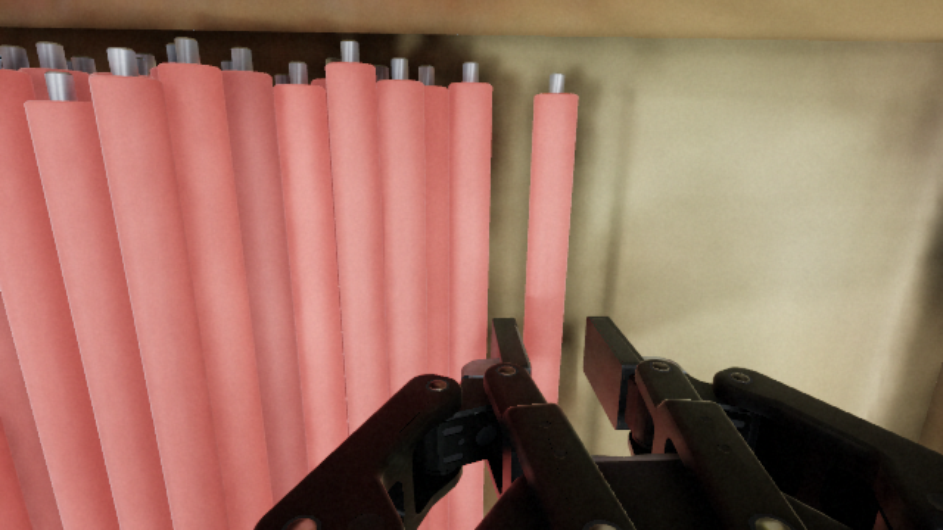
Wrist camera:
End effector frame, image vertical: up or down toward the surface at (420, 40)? Up.
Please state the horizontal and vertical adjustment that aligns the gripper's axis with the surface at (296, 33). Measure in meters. Left: 0.086 metres; up: 0.105 metres.
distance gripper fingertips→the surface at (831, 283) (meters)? 0.116 metres.
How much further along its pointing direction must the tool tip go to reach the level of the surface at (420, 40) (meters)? 0.020 metres.
